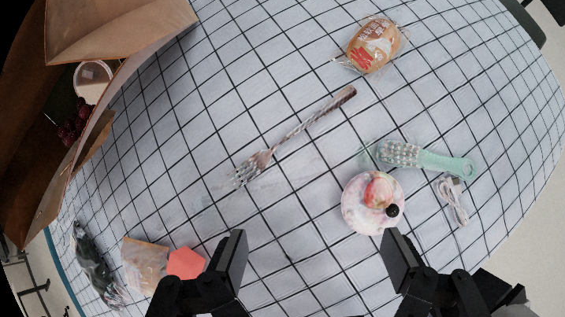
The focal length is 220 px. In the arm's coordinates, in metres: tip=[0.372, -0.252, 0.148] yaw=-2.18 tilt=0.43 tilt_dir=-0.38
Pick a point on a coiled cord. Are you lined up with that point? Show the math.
Coiled cord: at (457, 203)
Spot straight below the gripper: (319, 210)
Offset right in the picture ≈ 0.169 m
Offset up in the picture ≈ 0.004 m
Picture right, in the arm's axes = (cos(yaw), sin(yaw)) = (cos(-2.18), sin(-2.18)) = (-0.572, -0.820)
Picture up, in the arm's axes = (-sin(yaw), cos(yaw)) = (0.820, -0.572)
Move = offset right * picture right + offset up * picture up = 0.169 * (-0.572, -0.820) + 0.004 * (0.820, -0.572) = (-0.093, -0.141) m
Target = tip + move = (0.372, -0.252) + (-0.093, -0.141) = (0.279, -0.393) m
Length of the move = sqrt((-0.093)^2 + (-0.141)^2) = 0.169 m
Lined up (within 0.02 m)? 0.169 >= 0.02, so no
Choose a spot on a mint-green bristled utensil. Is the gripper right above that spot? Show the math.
Mint-green bristled utensil: at (388, 155)
Spot straight below the gripper: (319, 210)
Offset right in the picture ≈ 0.076 m
Offset up in the picture ≈ 0.061 m
Picture right, in the arm's axes = (cos(yaw), sin(yaw)) = (cos(-2.18), sin(-2.18)) = (-0.572, -0.820)
Picture up, in the arm's axes = (-sin(yaw), cos(yaw)) = (0.820, -0.572)
Move = offset right * picture right + offset up * picture up = 0.076 * (-0.572, -0.820) + 0.061 * (0.820, -0.572) = (0.007, -0.097) m
Target = tip + move = (0.372, -0.252) + (0.007, -0.097) = (0.379, -0.349) m
Length of the move = sqrt(0.007^2 + (-0.097)^2) = 0.097 m
Lined up (within 0.02 m)? 0.097 >= 0.02, so no
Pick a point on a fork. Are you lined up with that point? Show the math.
Fork: at (350, 91)
Spot straight below the gripper: (319, 210)
Offset right in the picture ≈ 0.037 m
Offset up in the picture ≈ 0.138 m
Picture right, in the arm's axes = (cos(yaw), sin(yaw)) = (cos(-2.18), sin(-2.18)) = (-0.572, -0.820)
Picture up, in the arm's axes = (-sin(yaw), cos(yaw)) = (0.820, -0.572)
Move = offset right * picture right + offset up * picture up = 0.037 * (-0.572, -0.820) + 0.138 * (0.820, -0.572) = (0.092, -0.109) m
Target = tip + move = (0.372, -0.252) + (0.092, -0.109) = (0.464, -0.361) m
Length of the move = sqrt(0.092^2 + (-0.109)^2) = 0.143 m
Lined up (within 0.02 m)? 0.143 >= 0.02, so no
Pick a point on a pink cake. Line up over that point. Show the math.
Pink cake: at (360, 207)
Spot straight below the gripper: (319, 210)
Offset right in the picture ≈ 0.040 m
Offset up in the picture ≈ 0.009 m
Picture right, in the arm's axes = (cos(yaw), sin(yaw)) = (cos(-2.18), sin(-2.18)) = (-0.572, -0.820)
Picture up, in the arm's axes = (-sin(yaw), cos(yaw)) = (0.820, -0.572)
Move = offset right * picture right + offset up * picture up = 0.040 * (-0.572, -0.820) + 0.009 * (0.820, -0.572) = (-0.015, -0.038) m
Target = tip + move = (0.372, -0.252) + (-0.015, -0.038) = (0.357, -0.290) m
Length of the move = sqrt((-0.015)^2 + (-0.038)^2) = 0.041 m
Lined up already (within 0.02 m)? 0.041 >= 0.02, so no
